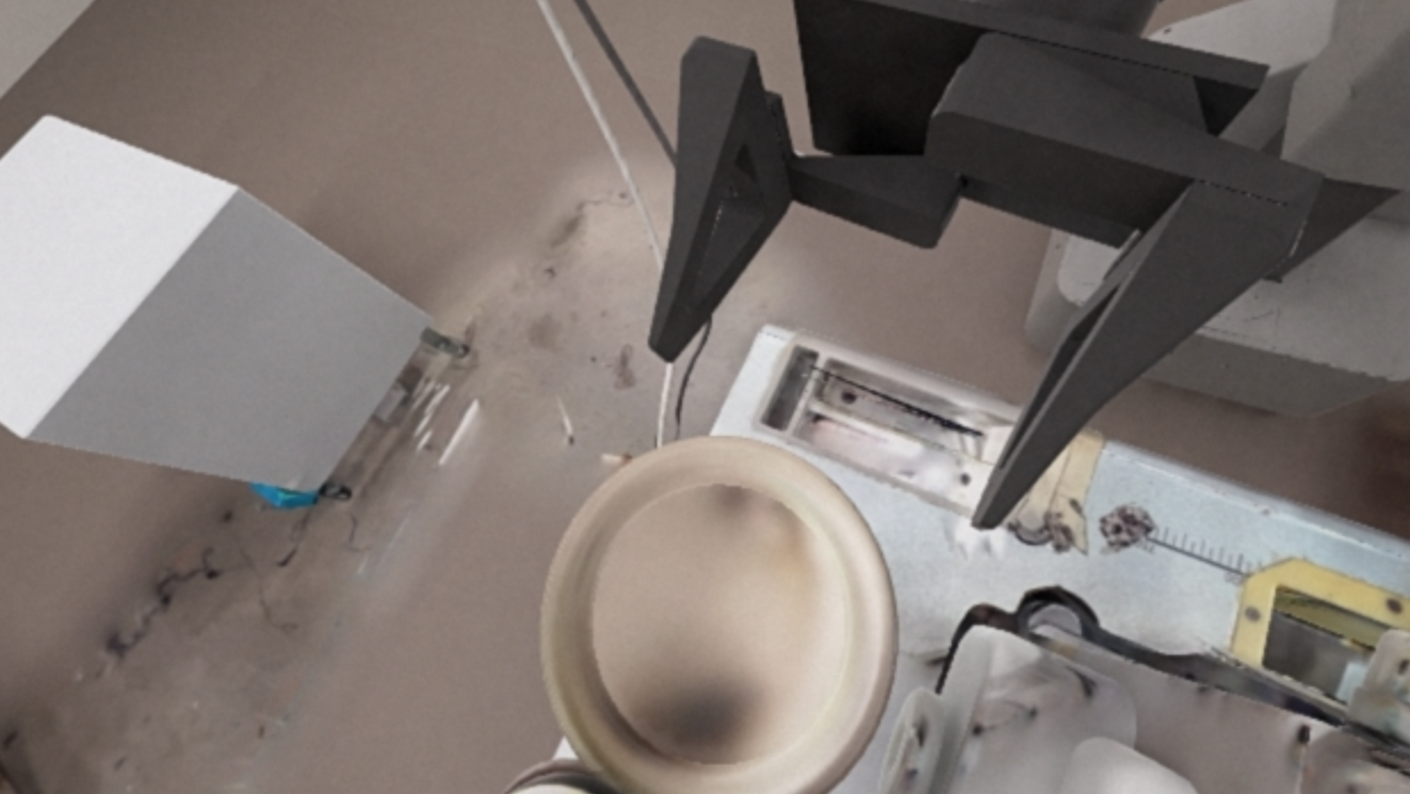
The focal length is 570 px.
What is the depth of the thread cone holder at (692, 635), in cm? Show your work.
True span ≈ 12.6 cm
Edges: (540, 635), (898, 635)
Span in the image = 898 − 540 = 358 px
Distance from the camera = focal length × true span / span in the image = 570 × 12.6 / 358 = 20.1 cm
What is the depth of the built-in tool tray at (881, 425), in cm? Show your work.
True span ≈ 9.2 cm
Edges: (861, 474), (906, 365)
Span in the image = √((906 − 861)² + (474 − 365)²) = 118 px
Distance from the camera = focal length × true span / span in the image = 570 × 9.2 / 118 = 44.4 cm
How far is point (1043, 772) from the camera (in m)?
0.235
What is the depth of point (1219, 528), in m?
0.362
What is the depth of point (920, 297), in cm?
126.7
